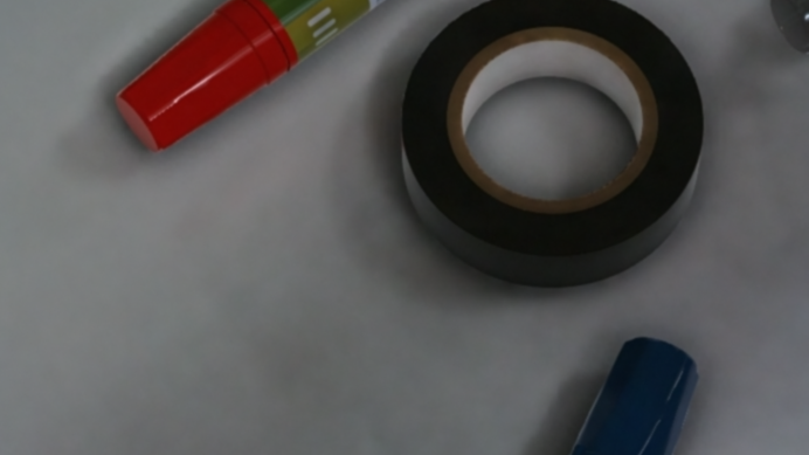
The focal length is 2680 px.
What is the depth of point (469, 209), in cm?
53.9
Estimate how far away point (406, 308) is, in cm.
54.9
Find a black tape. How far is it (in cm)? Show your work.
Location: (627, 225)
Edge pixels: (401, 138), (703, 138)
Span in the image = 703 - 401 = 302 px
Physical span: about 6.1 cm
Distance = focal length * physical span / span in the image = 2680 * 6.1 / 302 = 54.1 cm
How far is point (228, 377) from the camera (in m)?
0.544
